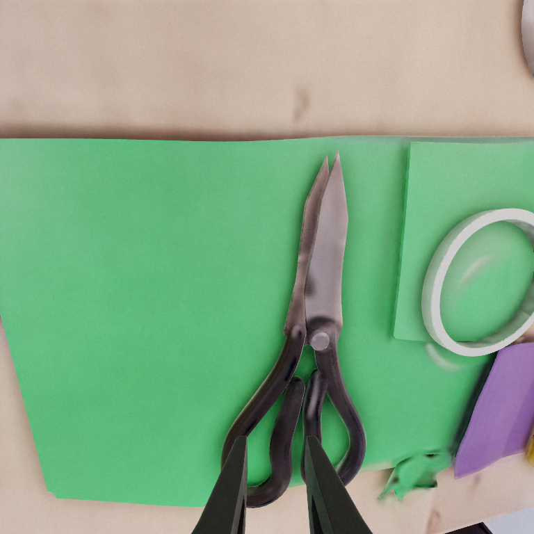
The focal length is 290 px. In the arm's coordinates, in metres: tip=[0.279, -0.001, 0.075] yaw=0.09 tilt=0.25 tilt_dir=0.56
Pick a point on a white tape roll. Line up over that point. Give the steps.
White tape roll: at (441, 252)
Spot straight below the gripper: (248, 356)
Gap right in the picture ≈ 0.102 m
Gap up in the picture ≈ 0.052 m
Picture right, in the arm's axes = (cos(yaw), sin(yaw)) = (cos(0.09), sin(0.09)) = (0.996, 0.090)
Picture up, in the arm's axes = (-sin(yaw), cos(yaw)) = (-0.090, 0.996)
Move = gap right × picture right + gap up × picture up = 0.102 × (0.996, 0.090) + 0.052 × (-0.090, 0.996) = (0.097, 0.061) m
Target = tip + move = (0.279, -0.001) + (0.097, 0.061) = (0.376, 0.060) m
Length of the move = √(0.097² + 0.061²) = 0.115 m
Lined up already (within 0.02 m)? 0.115 ≥ 0.02, so no
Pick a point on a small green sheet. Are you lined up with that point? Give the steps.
Small green sheet: at (453, 188)
Spot straight below the gripper: (248, 356)
Gap right in the picture ≈ 0.109 m
Gap up in the picture ≈ 0.085 m
Picture right, in the arm's axes = (cos(yaw), sin(yaw)) = (cos(0.09), sin(0.09)) = (0.996, 0.090)
Picture up, in the arm's axes = (-sin(yaw), cos(yaw)) = (-0.090, 0.996)
Move = gap right × picture right + gap up × picture up = 0.109 × (0.996, 0.090) + 0.085 × (-0.090, 0.996) = (0.101, 0.094) m
Target = tip + move = (0.279, -0.001) + (0.101, 0.094) = (0.380, 0.093) m
Length of the move = √(0.101² + 0.094²) = 0.138 m
Lined up (within 0.02 m)? 0.138 ≥ 0.02, so no
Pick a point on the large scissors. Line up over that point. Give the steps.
Large scissors: at (322, 215)
Spot straight below the gripper: (248, 356)
Gap right in the picture ≈ 0.035 m
Gap up in the picture ≈ 0.073 m
Picture right, in the arm's axes = (cos(yaw), sin(yaw)) = (cos(0.09), sin(0.09)) = (0.996, 0.090)
Picture up, in the arm's axes = (-sin(yaw), cos(yaw)) = (-0.090, 0.996)
Move = gap right × picture right + gap up × picture up = 0.035 × (0.996, 0.090) + 0.073 × (-0.090, 0.996) = (0.028, 0.076) m
Target = tip + move = (0.279, -0.001) + (0.028, 0.076) = (0.307, 0.075) m
Length of the move = √(0.028² + 0.076²) = 0.081 m
Lined up already (within 0.02 m)? 0.081 ≥ 0.02, so no
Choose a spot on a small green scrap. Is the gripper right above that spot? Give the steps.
Small green scrap: at (434, 464)
Spot straight below the gripper: (248, 356)
Gap right in the picture ≈ 0.132 m
Gap up in the picture ≈ -0.105 m
Picture right, in the arm's axes = (cos(yaw), sin(yaw)) = (cos(0.09), sin(0.09)) = (0.996, 0.090)
Picture up, in the arm's axes = (-sin(yaw), cos(yaw)) = (-0.090, 0.996)
Move = gap right × picture right + gap up × picture up = 0.132 × (0.996, 0.090) + (-0.105) × (-0.090, 0.996) = (0.141, -0.093) m
Target = tip + move = (0.279, -0.001) + (0.141, -0.093) = (0.420, -0.094) m
Length of the move = √(0.141² + (-0.093)²) = 0.169 m
Lined up (within 0.02 m)? 0.169 ≥ 0.02, so no
